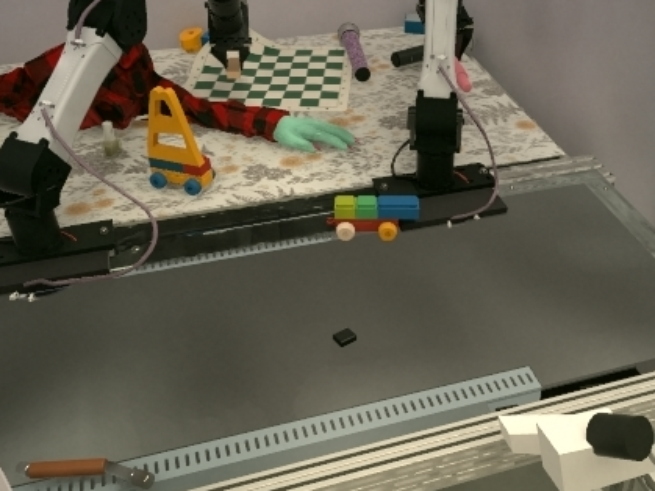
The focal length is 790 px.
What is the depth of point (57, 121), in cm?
109.4
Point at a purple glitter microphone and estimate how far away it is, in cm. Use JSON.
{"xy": [358, 64], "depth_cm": 167.8}
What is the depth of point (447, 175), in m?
1.29
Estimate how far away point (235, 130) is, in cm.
146.8
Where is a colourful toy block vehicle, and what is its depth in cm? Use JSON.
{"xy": [174, 166], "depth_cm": 129.7}
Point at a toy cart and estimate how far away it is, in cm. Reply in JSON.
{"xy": [390, 207], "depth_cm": 119.1}
